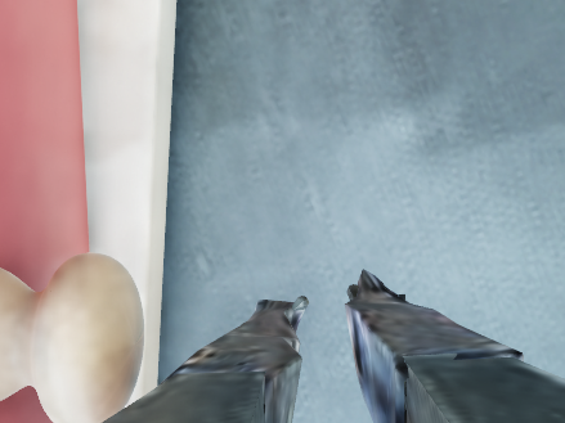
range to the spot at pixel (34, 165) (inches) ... 7
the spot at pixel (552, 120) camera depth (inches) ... 7
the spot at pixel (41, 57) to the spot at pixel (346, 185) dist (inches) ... 2
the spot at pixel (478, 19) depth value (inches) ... 7
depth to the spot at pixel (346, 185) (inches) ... 7
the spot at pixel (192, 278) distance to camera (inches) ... 8
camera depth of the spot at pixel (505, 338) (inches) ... 7
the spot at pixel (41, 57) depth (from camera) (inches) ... 7
